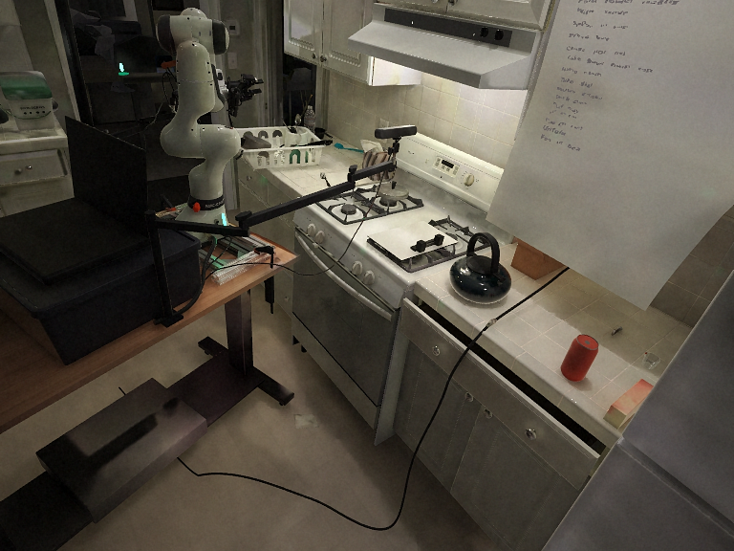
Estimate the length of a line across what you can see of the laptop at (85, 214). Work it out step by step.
Real size: about 41.2 cm
Endpoints: (42, 283), (131, 144)
Size in pixels = sqrt((131 - 42)^2 + (283 - 144)^2) = 165 px
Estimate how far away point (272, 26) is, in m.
3.120
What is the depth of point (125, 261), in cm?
120.8
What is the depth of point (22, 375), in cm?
109.5
